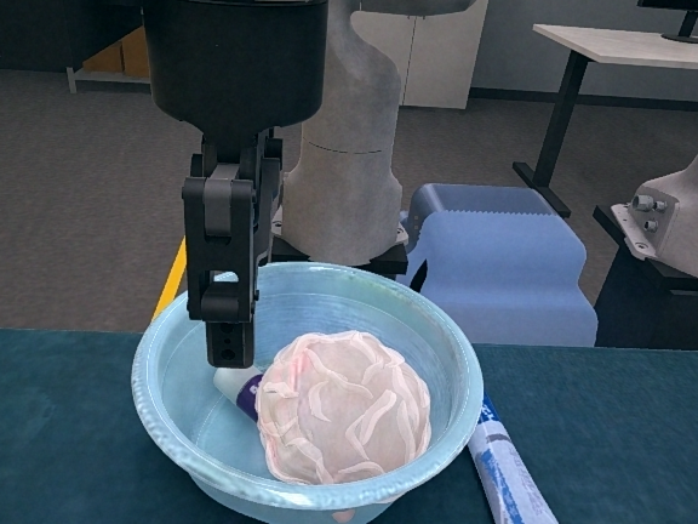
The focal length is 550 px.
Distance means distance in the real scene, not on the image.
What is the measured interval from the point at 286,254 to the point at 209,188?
476 mm

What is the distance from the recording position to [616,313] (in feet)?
2.752

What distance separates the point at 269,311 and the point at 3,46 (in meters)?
0.356

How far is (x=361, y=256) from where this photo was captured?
672mm

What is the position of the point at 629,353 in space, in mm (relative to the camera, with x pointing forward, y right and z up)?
(603, 303, -99)

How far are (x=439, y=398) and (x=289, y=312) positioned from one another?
0.542 ft

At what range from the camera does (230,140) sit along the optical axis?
0.216 meters

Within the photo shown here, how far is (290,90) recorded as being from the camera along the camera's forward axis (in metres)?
0.215

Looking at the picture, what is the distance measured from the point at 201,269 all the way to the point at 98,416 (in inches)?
12.67

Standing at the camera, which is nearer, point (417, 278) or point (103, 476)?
point (103, 476)

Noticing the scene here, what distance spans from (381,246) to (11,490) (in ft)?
1.484

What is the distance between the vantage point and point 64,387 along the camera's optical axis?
1.576 ft

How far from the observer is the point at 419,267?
76.9cm

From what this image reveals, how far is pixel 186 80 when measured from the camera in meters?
0.206

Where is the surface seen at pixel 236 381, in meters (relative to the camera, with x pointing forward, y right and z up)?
(0.457, -0.095, -0.100)

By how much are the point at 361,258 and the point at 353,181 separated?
0.101 metres

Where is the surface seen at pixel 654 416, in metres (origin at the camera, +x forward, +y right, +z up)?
(0.526, 0.288, -0.146)

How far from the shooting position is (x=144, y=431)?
0.450 metres

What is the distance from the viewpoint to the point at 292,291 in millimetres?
519

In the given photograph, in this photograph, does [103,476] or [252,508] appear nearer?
[252,508]

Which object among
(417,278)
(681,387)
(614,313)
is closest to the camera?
(681,387)

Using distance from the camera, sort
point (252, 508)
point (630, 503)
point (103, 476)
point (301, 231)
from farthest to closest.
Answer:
1. point (301, 231)
2. point (630, 503)
3. point (103, 476)
4. point (252, 508)

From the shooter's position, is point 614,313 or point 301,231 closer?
point 301,231
